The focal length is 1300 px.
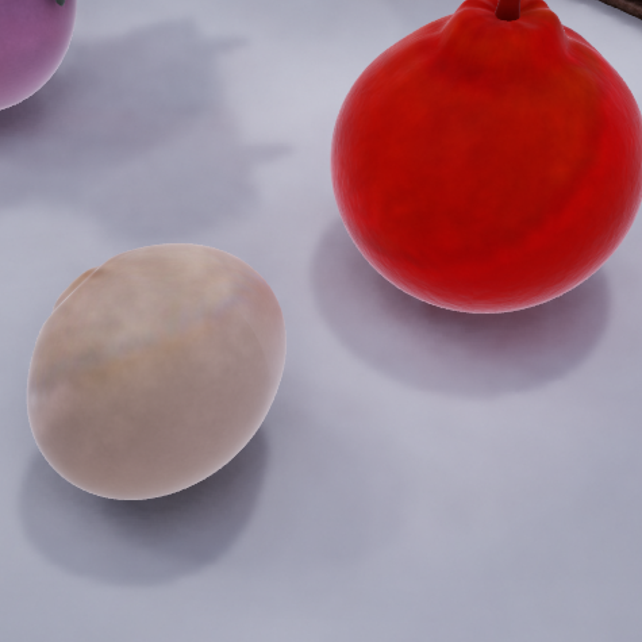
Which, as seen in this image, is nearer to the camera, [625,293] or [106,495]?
[106,495]

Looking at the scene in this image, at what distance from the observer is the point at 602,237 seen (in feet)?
1.04

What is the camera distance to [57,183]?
38.2 cm

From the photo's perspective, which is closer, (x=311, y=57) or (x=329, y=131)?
(x=329, y=131)

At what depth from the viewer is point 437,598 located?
0.933 feet

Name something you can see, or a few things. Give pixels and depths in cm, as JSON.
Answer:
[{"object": "round red fruit", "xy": [510, 116], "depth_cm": 30.4}]

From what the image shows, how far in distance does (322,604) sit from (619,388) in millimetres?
104

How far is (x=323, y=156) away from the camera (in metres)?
0.40

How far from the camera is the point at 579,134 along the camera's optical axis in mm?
309

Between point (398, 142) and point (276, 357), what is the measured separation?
0.218 feet

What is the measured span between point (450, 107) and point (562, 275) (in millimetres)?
50

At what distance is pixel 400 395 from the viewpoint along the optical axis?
1.077 ft

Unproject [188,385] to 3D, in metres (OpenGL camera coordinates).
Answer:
(-0.027, -0.013, -0.260)

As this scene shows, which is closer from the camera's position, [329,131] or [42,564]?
[42,564]

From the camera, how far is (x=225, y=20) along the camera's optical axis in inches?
17.93

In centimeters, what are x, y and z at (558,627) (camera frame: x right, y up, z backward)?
(5.1, -6.6, -28.1)

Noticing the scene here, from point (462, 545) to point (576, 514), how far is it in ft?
0.10

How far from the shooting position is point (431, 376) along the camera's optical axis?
13.15 inches
